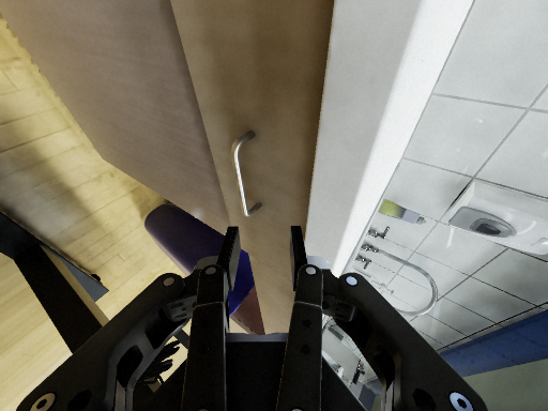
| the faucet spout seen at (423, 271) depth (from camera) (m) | 0.868 |
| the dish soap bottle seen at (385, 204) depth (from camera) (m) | 0.816 |
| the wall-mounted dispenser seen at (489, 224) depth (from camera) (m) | 0.597 |
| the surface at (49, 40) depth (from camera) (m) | 0.376 |
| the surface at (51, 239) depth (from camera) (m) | 0.730 |
